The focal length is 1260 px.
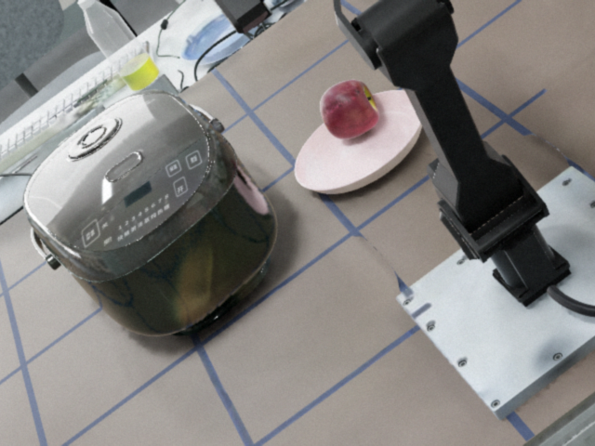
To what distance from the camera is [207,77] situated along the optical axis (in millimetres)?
2193

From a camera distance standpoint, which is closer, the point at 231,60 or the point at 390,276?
the point at 390,276

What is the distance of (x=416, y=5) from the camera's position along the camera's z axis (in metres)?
1.032

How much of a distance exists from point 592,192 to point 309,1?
0.962 m

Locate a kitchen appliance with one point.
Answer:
(117,218)

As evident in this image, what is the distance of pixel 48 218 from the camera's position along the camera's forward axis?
62.23 inches

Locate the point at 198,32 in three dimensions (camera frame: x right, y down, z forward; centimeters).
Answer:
(-20.0, -38.4, 254.7)

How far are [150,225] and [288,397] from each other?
26.3cm

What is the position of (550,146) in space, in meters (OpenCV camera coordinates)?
(0.301, -0.091, 1.495)

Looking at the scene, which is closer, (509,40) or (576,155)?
(576,155)

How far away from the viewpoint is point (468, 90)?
66.59 inches

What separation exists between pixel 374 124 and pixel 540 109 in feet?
0.816

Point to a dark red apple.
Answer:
(346, 103)

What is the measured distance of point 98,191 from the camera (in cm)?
155.5

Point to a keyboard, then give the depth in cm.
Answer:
(13, 153), 260.0 cm

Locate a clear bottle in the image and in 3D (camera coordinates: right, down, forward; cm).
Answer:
[104, 34], at (-37.7, -36.8, 246.8)

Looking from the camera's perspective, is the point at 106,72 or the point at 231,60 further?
the point at 106,72

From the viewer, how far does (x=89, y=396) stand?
163.2 cm

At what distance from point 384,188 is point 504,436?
0.507 m

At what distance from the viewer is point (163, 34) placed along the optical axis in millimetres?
2709

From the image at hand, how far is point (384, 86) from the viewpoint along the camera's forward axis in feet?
5.989
